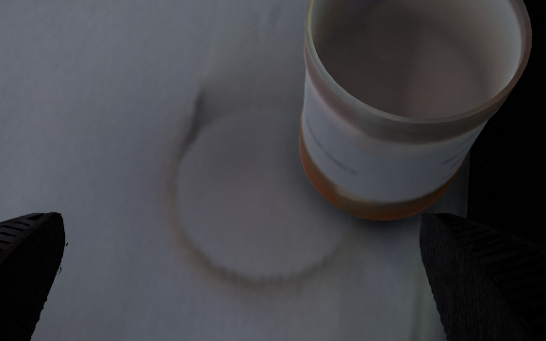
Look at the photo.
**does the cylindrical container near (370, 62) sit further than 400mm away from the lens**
No.

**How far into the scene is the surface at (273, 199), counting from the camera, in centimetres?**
25.5

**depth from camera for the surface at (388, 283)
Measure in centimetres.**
24.2

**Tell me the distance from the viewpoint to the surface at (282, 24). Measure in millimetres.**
286

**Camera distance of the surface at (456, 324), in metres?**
0.130

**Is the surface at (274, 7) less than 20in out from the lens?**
Yes.

